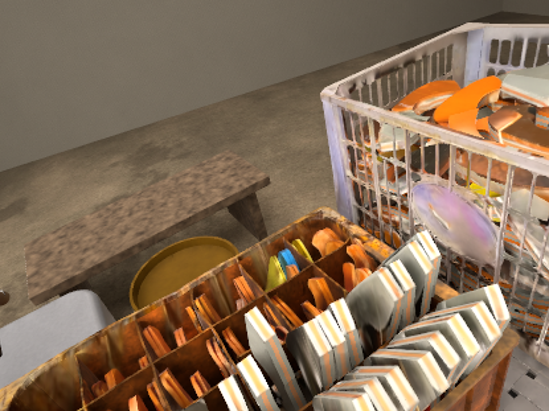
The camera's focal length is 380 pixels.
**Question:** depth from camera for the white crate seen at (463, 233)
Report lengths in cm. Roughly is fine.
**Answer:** around 43 cm

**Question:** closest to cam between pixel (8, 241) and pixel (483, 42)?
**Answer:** pixel (483, 42)

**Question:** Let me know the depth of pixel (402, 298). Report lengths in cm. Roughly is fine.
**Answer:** around 33 cm

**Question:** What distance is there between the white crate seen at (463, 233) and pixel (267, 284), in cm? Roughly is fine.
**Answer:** around 26 cm

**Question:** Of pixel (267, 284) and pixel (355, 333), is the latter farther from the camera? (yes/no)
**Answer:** no

